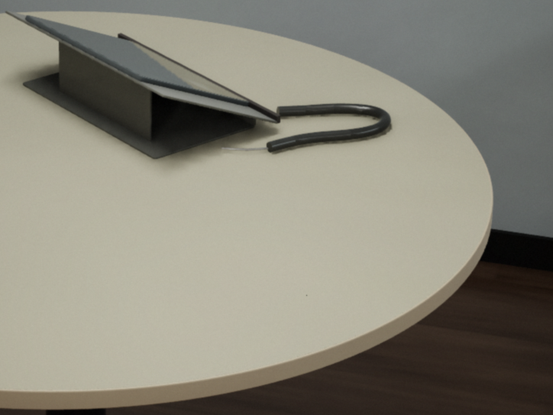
Of pixel <107, 308> and the black bent tube near <344, 111>, the one sitting further away is the black bent tube near <344, 111>.
Measured from the camera, the tablet stand near <172, 123> is 10.0 feet away.
Seen from the camera, of pixel <525, 64> and pixel <194, 329> the further one is pixel <525, 64>.
Judging by eye, pixel <225, 361> is 8.3 feet from the camera.
In the real scene, the black bent tube near <344, 111> and the tablet stand near <172, 123> are separated by 0.7 feet, point to point.
The distance of pixel <169, 173> from pixel <225, 361> is about 1.5 feet.
Relative to the camera, pixel <372, 107> sits at a depth of 10.2 feet.
